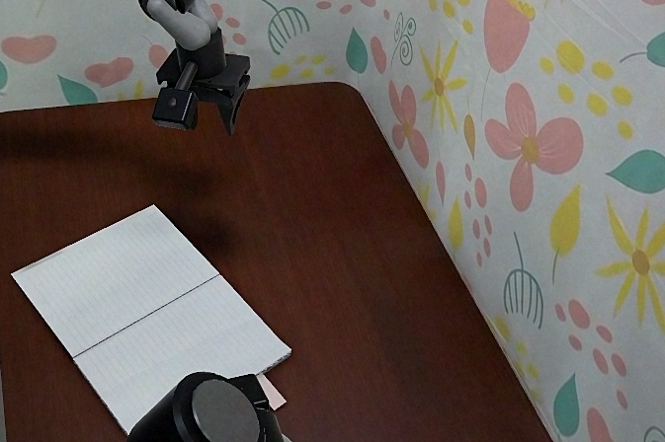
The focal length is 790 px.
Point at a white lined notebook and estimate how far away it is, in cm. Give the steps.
Position in the image: (140, 332)
Edges: (77, 367), (215, 268)
Size in pixels = √((215 − 77)² + (367 − 268)²) = 170 px
Real size ≈ 21.2 cm
Depth = focal length × real size ÷ size in pixels = 790 × 21.2 ÷ 170 = 98.5 cm
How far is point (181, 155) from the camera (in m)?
1.162
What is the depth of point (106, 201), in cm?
107.9
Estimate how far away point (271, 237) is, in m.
1.078
